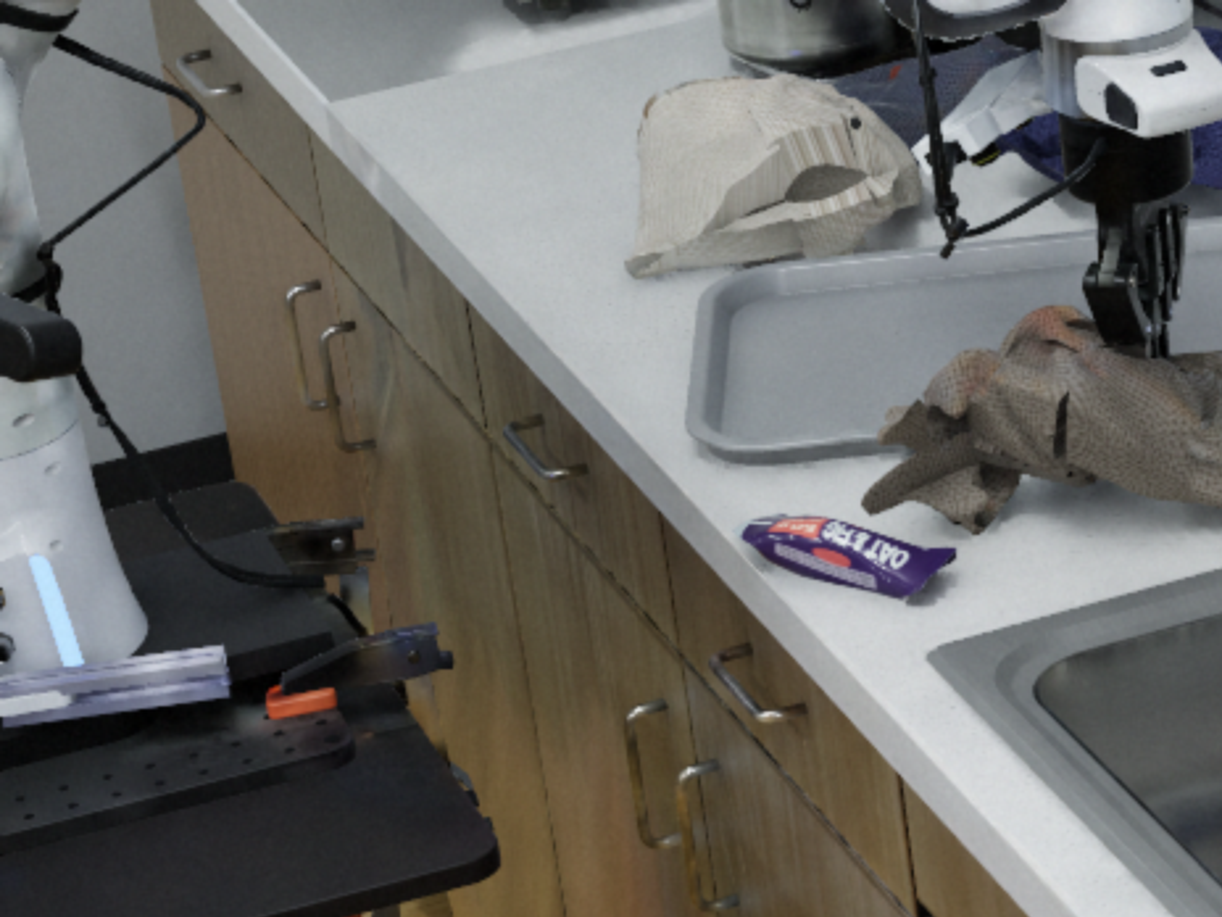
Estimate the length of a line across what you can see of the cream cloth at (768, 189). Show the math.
Physical size ≈ 12.4 cm
Edges: (756, 79), (776, 255)
Size in pixels = √((776 − 756)² + (255 − 79)²) = 177 px
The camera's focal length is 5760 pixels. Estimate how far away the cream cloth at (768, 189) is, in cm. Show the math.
Depth = focal length × physical size / size in pixels = 5760 × 12.4 / 177 = 403.5 cm
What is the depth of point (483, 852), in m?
3.181
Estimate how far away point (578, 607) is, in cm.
398.7
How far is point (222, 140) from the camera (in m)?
4.774
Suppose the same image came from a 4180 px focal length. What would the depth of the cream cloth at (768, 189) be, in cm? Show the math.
Depth = focal length × physical size / size in pixels = 4180 × 12.4 / 177 = 292.8 cm
